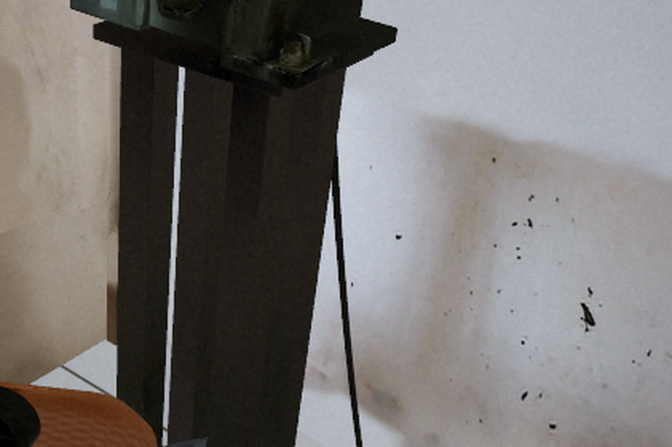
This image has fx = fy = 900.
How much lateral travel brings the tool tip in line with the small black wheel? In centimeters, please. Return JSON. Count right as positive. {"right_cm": -17.9}
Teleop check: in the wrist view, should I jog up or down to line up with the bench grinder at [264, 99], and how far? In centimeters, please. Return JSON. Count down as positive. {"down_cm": -12.2}
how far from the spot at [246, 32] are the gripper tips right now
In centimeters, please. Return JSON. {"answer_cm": 36.6}
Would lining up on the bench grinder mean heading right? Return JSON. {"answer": false}
